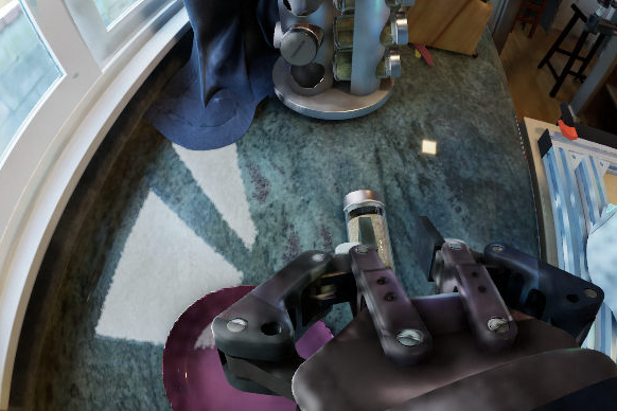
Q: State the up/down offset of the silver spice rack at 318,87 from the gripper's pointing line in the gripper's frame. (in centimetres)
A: up 9.3
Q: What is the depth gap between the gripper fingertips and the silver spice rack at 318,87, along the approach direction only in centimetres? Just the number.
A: 26.5
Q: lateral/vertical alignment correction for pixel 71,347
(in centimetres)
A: left 37.2, down 20.5
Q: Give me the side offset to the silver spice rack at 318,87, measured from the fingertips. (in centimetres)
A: left 6.0
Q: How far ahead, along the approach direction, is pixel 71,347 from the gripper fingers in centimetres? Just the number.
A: 1.5
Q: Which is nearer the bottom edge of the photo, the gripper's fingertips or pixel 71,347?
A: Pixel 71,347.
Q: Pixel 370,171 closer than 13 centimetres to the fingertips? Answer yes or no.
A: No.
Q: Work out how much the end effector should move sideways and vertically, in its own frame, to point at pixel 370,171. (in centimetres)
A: right 0.9, down 1.4
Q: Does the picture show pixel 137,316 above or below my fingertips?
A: Below.
